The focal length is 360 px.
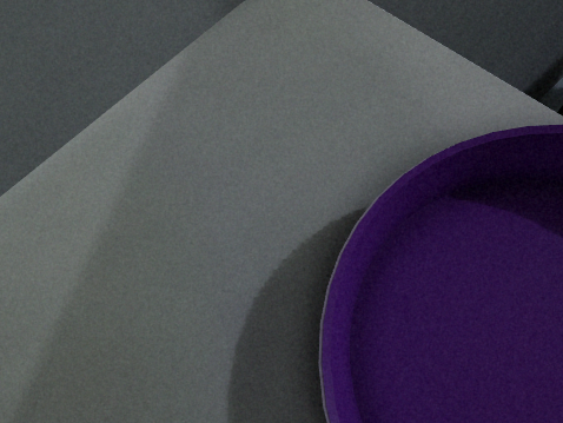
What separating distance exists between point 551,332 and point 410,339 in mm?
31

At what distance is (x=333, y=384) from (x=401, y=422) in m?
0.02

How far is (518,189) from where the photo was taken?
89 millimetres

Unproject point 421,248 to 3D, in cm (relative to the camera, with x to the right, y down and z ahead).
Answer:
(3.6, 1.0, 9.0)

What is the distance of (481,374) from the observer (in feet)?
0.25

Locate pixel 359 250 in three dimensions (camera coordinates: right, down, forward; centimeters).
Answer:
(1.8, 0.9, 7.9)

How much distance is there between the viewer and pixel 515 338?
0.08 metres

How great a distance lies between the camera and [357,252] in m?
0.08

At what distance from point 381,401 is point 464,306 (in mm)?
29

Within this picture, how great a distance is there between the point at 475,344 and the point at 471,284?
0.01m

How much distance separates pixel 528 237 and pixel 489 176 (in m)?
0.02

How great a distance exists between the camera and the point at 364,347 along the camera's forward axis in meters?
0.09

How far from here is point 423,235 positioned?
9.1cm

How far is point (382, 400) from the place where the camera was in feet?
0.26

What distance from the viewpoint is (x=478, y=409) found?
0.244ft

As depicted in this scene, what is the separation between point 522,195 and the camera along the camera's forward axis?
88mm

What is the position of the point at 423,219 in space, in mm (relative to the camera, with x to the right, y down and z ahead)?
(38, 2, 92)

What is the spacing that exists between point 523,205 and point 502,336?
1.32 inches
